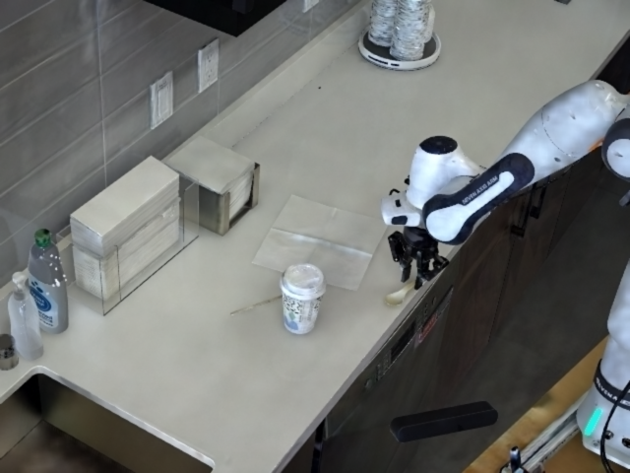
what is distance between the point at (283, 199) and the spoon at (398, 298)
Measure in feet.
1.3 ft
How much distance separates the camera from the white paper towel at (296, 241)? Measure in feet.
8.1 ft
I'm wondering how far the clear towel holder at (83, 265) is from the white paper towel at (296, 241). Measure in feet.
1.6 ft
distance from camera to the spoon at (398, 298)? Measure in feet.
7.7 ft
